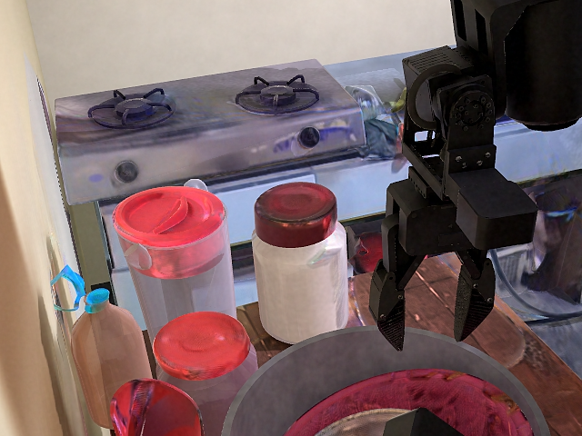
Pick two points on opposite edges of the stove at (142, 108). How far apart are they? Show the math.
True size ≈ 20.5 cm
Edges: (88, 111), (175, 107)
Size in pixels = √((175 - 88)² + (111 - 107)²) = 87 px
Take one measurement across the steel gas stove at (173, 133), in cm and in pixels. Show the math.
True size ≈ 69.4 cm
Edges: (58, 153), (358, 103)
Size in pixels = √((358 - 58)² + (153 - 103)²) = 304 px
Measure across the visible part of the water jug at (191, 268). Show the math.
True size ≈ 12.0 cm
Edges: (134, 287), (230, 256)
Size in pixels = √((230 - 134)² + (287 - 256)²) = 101 px
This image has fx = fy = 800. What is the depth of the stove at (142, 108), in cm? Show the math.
Distance = focal length × true size / size in pixels = 800 × 20.5 / 87 = 188.5 cm
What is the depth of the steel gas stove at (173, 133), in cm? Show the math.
Distance = focal length × true size / size in pixels = 800 × 69.4 / 304 = 182.6 cm
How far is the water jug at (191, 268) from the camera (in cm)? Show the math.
Distance = focal length × true size / size in pixels = 800 × 12.0 / 101 = 95.0 cm
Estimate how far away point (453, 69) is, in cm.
61.5
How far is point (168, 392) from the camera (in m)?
0.866
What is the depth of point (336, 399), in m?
0.870
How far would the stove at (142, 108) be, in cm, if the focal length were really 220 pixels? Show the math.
Distance = focal length × true size / size in pixels = 220 × 20.5 / 87 = 51.8 cm
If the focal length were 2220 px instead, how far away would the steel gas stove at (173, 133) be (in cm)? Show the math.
Distance = focal length × true size / size in pixels = 2220 × 69.4 / 304 = 506.8 cm
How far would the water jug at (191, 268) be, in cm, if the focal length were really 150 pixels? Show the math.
Distance = focal length × true size / size in pixels = 150 × 12.0 / 101 = 17.8 cm
